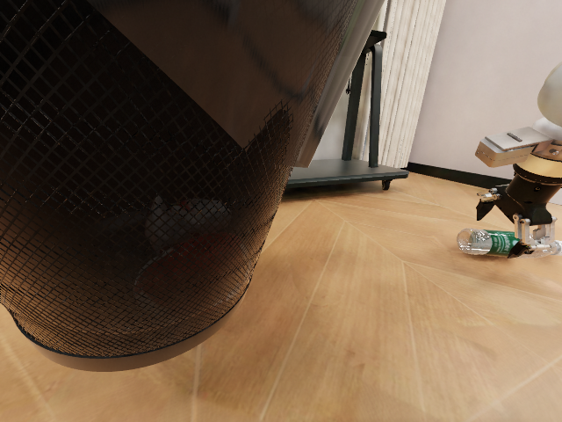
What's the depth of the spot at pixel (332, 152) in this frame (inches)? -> 46.7 inches.
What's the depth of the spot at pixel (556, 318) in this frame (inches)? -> 10.9 inches.
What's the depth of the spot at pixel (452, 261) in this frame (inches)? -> 15.6 inches.
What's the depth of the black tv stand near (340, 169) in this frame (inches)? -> 33.2 inches.
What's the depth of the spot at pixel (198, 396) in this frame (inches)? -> 7.7 inches.
